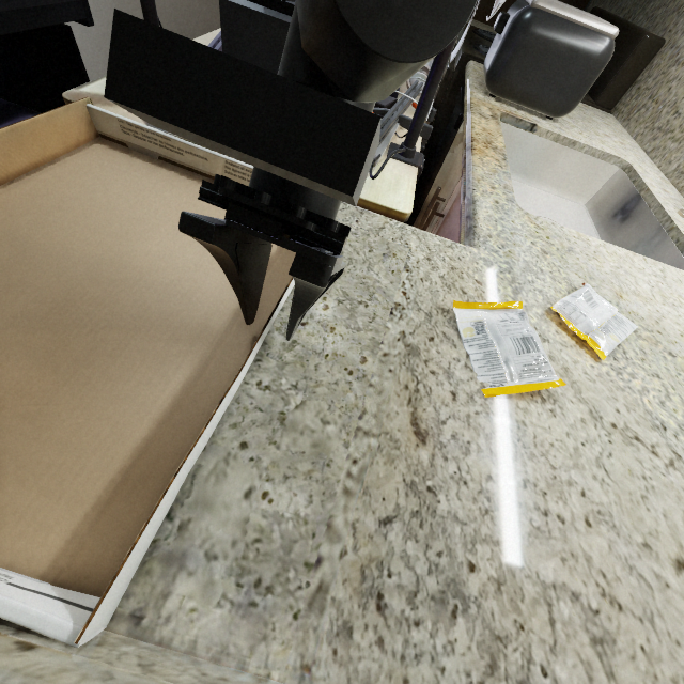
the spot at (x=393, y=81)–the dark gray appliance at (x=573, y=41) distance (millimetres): 1115
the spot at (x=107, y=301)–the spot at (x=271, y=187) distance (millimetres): 196
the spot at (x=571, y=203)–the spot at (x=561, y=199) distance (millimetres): 34
